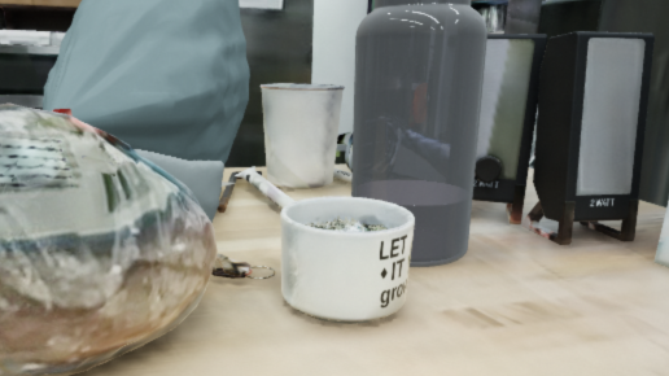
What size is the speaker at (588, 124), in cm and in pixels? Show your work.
Actual size ~ 14.9 cm
Edges: (579, 221), (597, 32)
Apparent size = sqrt((597 - 579)**2 + (221 - 32)**2) = 190 px
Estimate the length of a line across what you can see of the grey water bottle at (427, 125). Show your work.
Actual size ~ 8.7 cm
Edges: (354, 123), (478, 127)
Apparent size = sqrt((478 - 354)**2 + (127 - 123)**2) = 124 px
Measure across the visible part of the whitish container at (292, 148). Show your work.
Actual size ~ 8.4 cm
Edges: (264, 135), (336, 137)
Apparent size = sqrt((336 - 264)**2 + (137 - 135)**2) = 72 px
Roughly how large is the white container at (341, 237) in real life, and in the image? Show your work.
Actual size ~ 7.4 cm
Edges: (281, 256), (409, 263)
Apparent size = sqrt((409 - 281)**2 + (263 - 256)**2) = 128 px
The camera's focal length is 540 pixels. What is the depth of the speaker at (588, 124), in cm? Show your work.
Distance from the camera = focal length * actual size / apparent size = 540 * 14.9 / 190 = 42.3 cm
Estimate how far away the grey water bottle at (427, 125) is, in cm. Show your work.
Distance from the camera = focal length * actual size / apparent size = 540 * 8.7 / 124 = 37.9 cm
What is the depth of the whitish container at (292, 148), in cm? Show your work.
Distance from the camera = focal length * actual size / apparent size = 540 * 8.4 / 72 = 63.0 cm
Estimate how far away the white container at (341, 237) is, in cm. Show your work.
Distance from the camera = focal length * actual size / apparent size = 540 * 7.4 / 128 = 31.2 cm
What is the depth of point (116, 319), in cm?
23.7
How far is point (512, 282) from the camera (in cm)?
37.1
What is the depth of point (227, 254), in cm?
41.4
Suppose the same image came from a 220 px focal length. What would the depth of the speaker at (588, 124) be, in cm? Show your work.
Distance from the camera = focal length * actual size / apparent size = 220 * 14.9 / 190 = 17.3 cm
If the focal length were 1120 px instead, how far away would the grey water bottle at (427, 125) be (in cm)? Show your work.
Distance from the camera = focal length * actual size / apparent size = 1120 * 8.7 / 124 = 78.6 cm
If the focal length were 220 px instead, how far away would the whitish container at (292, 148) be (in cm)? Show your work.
Distance from the camera = focal length * actual size / apparent size = 220 * 8.4 / 72 = 25.7 cm
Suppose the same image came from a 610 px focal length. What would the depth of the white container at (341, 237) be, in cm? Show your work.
Distance from the camera = focal length * actual size / apparent size = 610 * 7.4 / 128 = 35.3 cm
